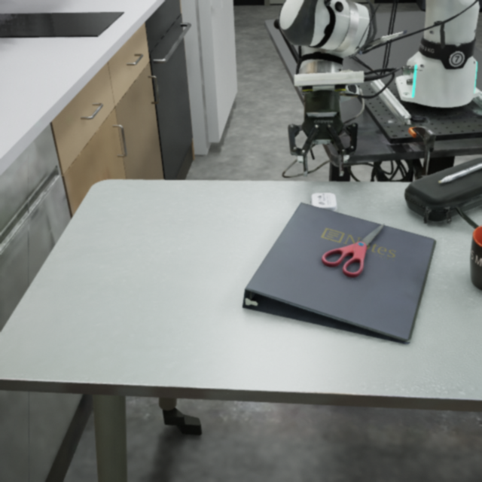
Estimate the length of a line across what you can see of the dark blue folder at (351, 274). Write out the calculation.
Physical size ≈ 26.0 cm
Opposite edges: (267, 253), (423, 293)
Size in pixels = √((423 − 267)² + (293 − 253)²) = 161 px
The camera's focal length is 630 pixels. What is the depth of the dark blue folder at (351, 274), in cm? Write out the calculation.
Depth = focal length × physical size / size in pixels = 630 × 26.0 / 161 = 101.7 cm
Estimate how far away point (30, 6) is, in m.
2.327
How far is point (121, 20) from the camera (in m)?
2.088
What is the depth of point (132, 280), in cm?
107.9
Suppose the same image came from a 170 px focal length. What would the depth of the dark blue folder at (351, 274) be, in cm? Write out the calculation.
Depth = focal length × physical size / size in pixels = 170 × 26.0 / 161 = 27.5 cm
